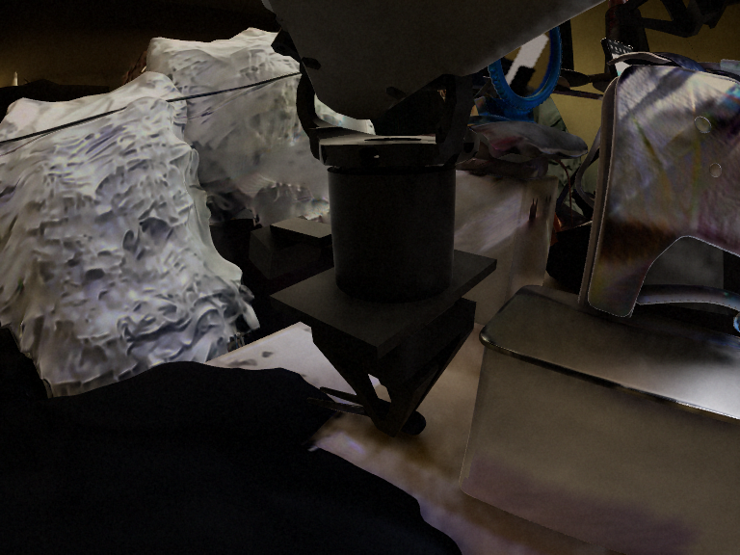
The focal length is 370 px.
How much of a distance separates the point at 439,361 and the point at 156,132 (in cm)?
58.2

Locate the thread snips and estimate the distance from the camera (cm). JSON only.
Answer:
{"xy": [345, 409], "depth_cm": 22.7}

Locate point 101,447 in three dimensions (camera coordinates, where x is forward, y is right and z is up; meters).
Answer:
(0.159, -0.154, -0.098)

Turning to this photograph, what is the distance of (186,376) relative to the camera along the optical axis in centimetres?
24.4

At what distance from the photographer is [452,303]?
6.47 inches

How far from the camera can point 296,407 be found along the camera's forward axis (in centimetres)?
23.3

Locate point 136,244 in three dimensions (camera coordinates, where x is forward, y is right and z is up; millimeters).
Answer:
(510, -372, 53)

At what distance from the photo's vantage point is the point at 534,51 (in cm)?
30.6

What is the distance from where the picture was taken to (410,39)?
82 mm

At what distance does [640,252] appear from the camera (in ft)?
0.461

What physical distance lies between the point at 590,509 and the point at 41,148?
762 mm

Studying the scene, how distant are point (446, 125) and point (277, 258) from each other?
136mm

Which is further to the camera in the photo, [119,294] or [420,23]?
[119,294]

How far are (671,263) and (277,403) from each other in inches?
10.30

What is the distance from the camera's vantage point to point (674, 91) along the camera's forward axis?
112 millimetres

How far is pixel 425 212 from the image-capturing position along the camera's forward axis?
0.142 meters

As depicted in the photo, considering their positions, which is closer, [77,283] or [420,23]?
[420,23]

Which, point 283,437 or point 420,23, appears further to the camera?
point 283,437
